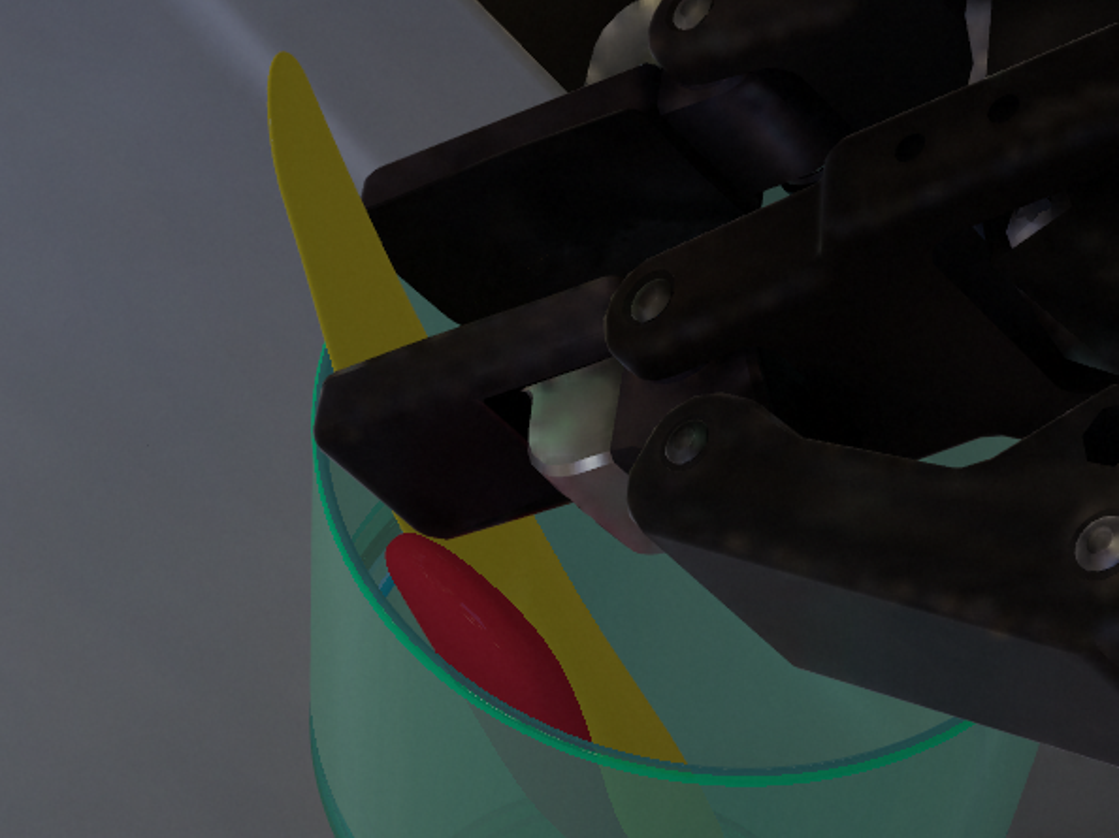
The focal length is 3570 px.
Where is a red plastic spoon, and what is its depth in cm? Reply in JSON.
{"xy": [453, 609], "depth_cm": 34.3}
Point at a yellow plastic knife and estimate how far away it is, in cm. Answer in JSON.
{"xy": [341, 270], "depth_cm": 35.3}
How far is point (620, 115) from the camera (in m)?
0.345
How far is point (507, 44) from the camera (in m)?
0.587
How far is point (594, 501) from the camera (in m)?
0.327
